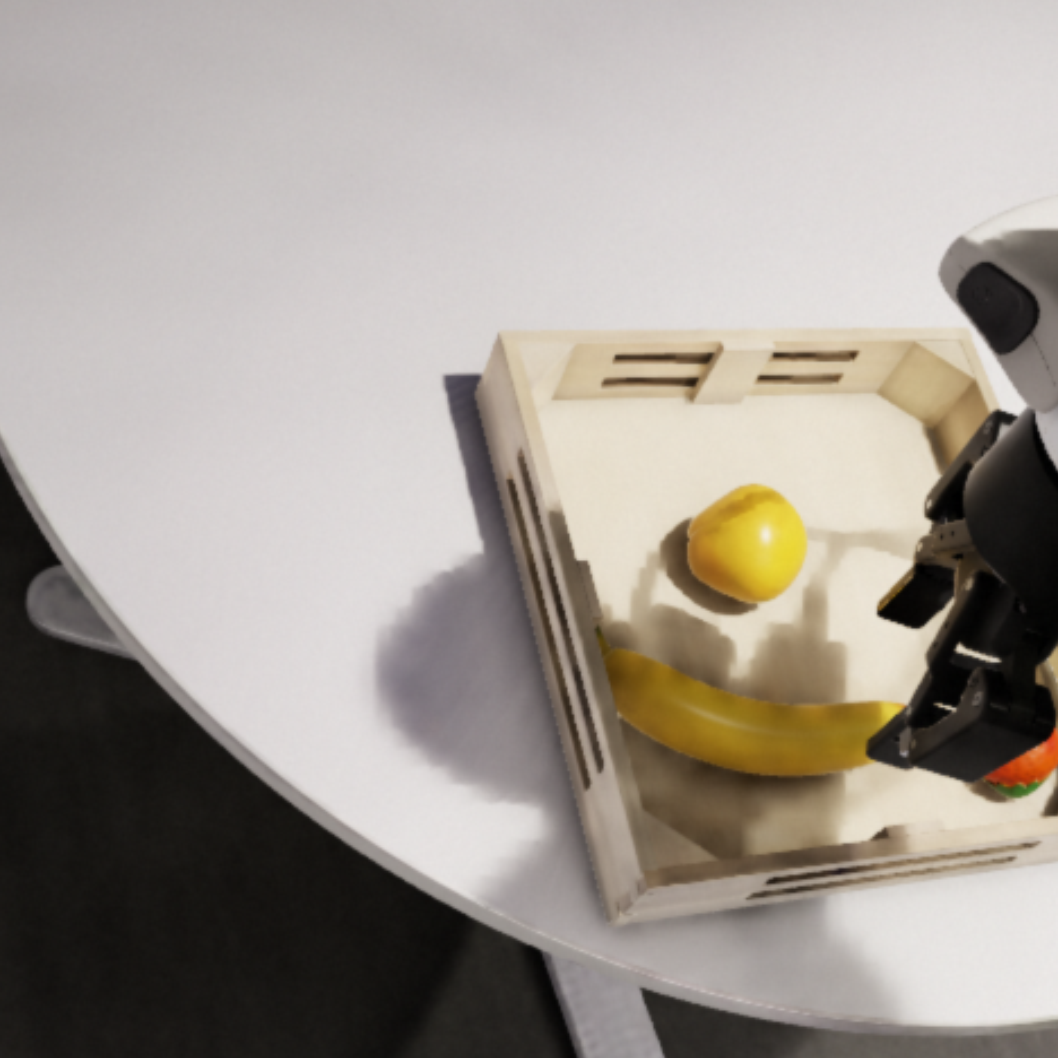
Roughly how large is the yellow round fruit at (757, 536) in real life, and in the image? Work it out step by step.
True size ≈ 5.7 cm
Opposite edges: (709, 585), (790, 503)
Size in the image = √((790 − 709)² + (585 − 503)²) = 115 px
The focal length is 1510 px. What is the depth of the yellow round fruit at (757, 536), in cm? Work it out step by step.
Depth = focal length × true size ÷ size in the image = 1510 × 5.7 ÷ 115 = 74.8 cm
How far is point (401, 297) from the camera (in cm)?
82.5
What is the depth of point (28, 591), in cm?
149.3
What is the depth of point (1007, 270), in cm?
47.0
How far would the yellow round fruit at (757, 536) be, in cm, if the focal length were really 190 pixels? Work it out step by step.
Depth = focal length × true size ÷ size in the image = 190 × 5.7 ÷ 115 = 9.4 cm
